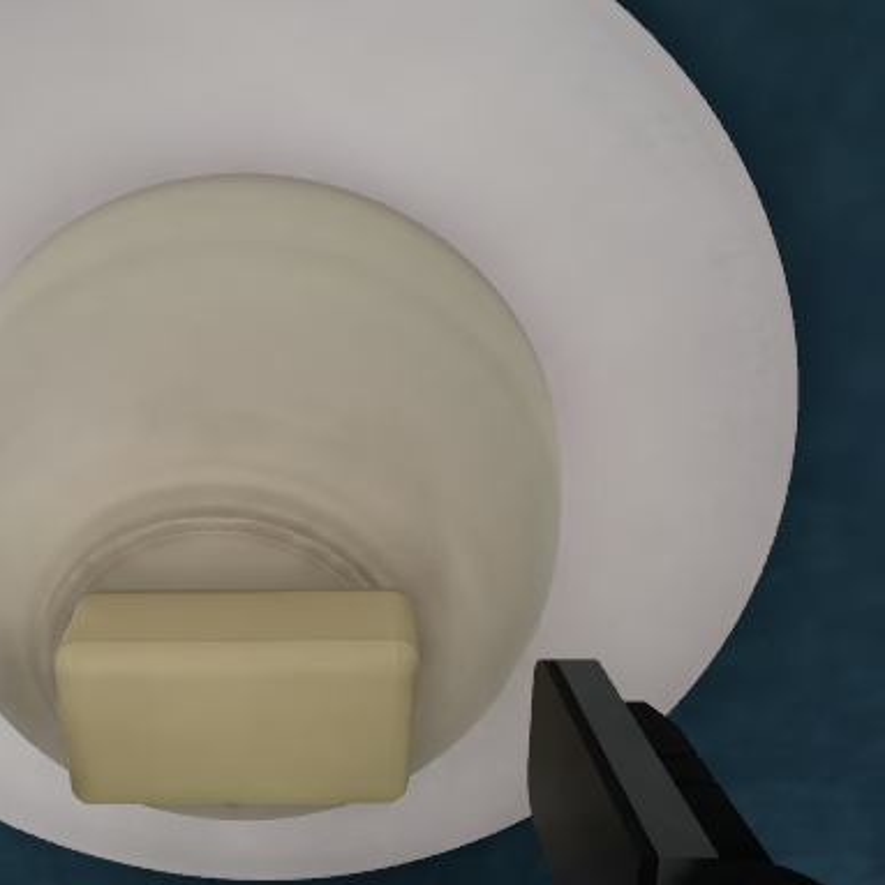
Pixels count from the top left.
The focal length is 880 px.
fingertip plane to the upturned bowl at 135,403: 10 mm
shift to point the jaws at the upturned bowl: left 14 mm, up 39 mm
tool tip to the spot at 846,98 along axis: 60 mm
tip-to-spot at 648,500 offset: right 72 mm, up 9 mm, forward 62 mm
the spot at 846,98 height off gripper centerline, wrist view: up 82 mm
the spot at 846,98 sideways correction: right 99 mm
